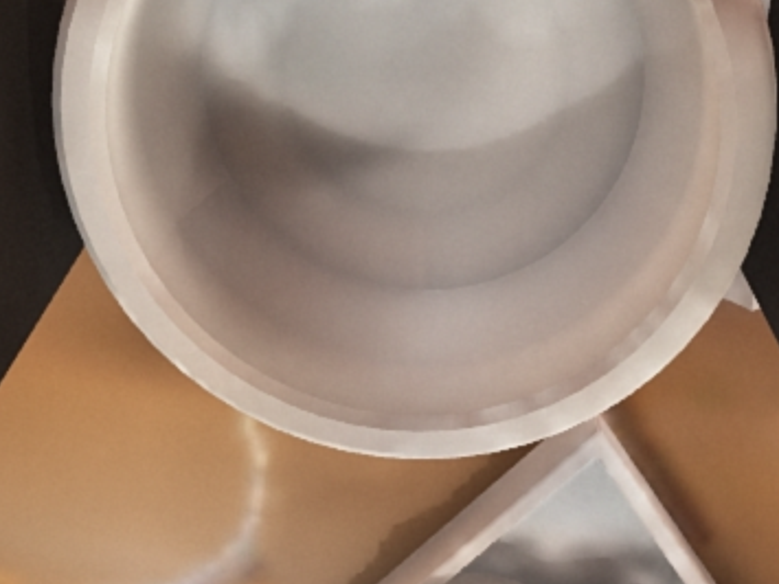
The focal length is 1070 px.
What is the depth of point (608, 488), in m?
0.170
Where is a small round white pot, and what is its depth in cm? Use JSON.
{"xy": [371, 5], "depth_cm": 10.4}
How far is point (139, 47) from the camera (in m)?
0.091
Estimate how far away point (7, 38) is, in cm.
7.6
